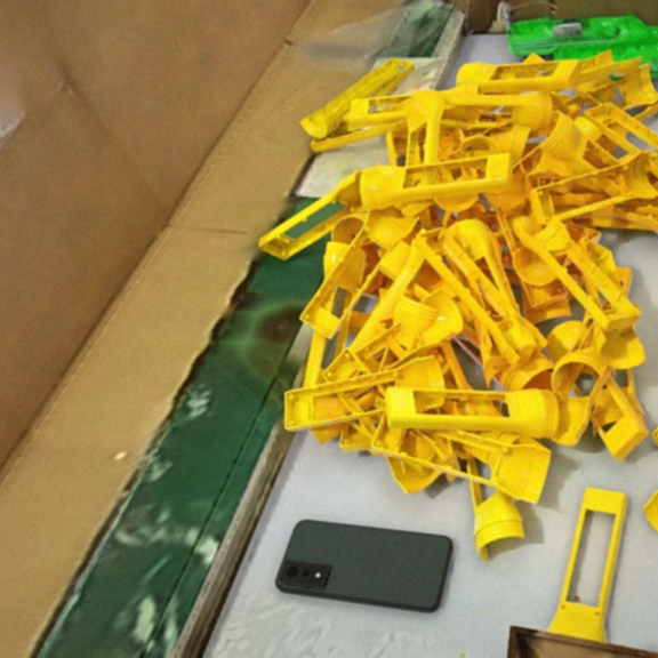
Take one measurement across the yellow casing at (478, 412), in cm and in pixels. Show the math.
Real span ≈ 16.4 cm
Opposite edges: (386, 411), (558, 413)
Apparent span = √((558 - 386)² + (413 - 411)²) = 172 px
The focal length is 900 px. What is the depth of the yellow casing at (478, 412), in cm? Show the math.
Depth = focal length × real span / apparent span = 900 × 16.4 / 172 = 85.8 cm
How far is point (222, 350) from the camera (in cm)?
98.8
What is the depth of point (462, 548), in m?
0.84
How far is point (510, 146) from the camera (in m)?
1.09
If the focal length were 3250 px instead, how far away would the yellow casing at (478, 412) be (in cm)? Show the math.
Depth = focal length × real span / apparent span = 3250 × 16.4 / 172 = 309.9 cm
